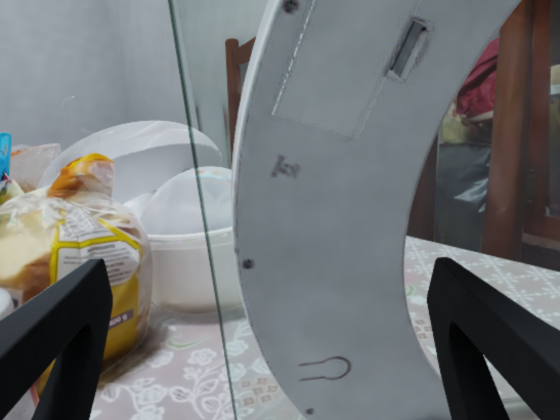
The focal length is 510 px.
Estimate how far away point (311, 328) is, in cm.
16.3
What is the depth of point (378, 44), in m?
0.117
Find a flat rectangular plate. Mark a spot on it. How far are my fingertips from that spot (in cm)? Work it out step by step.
Where the fingertips would meet: pixel (270, 277), depth: about 12.0 cm
Flat rectangular plate: pixel (331, 70), depth: about 11.9 cm
Forward = object depth - fingertip depth = 11.9 - 12.0 = -0.1 cm
Right of the fingertips: about 1.4 cm
Down from the fingertips: about -4.9 cm
Straight-line distance = sqrt(forward^2 + right^2 + down^2) = sqrt((-0.1)^2 + 1.4^2 + (-4.9)^2) = 5.1 cm
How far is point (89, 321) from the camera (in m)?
0.106
